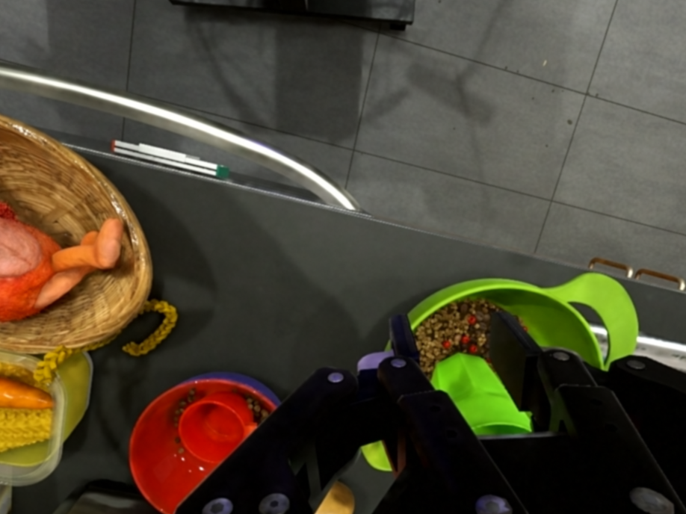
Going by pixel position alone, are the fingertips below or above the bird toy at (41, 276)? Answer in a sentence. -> The fingertips appear below the bird toy at (41, 276) in the image.
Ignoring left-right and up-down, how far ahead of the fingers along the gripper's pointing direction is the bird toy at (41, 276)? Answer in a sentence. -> Along the gripper's pointing direction, the bird toy at (41, 276) lies ahead of the fingertips by 15.2 cm.
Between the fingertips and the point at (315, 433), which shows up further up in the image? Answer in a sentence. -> In the image, the fingertips appear further up.
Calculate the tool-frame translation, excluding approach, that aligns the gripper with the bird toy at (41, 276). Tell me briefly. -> It's 27.2 cm to the left and 2.1 cm down.
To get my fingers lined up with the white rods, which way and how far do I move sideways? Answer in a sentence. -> The left/right displacement of the white rods relative to the tool tip is 21.1 cm to the left.
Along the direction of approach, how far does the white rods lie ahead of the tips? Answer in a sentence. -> Depth-wise, along the approach, the white rods lie in front of the fingers by 26.8 cm.
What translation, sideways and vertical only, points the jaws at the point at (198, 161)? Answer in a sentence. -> To point right at the point at (198, 161), I need to shift 18.7 cm to the left and 5.5 cm up.
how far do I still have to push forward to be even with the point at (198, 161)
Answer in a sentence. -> The remaining forward travel before the fingers are even with the point at (198, 161) is 27.0 cm.
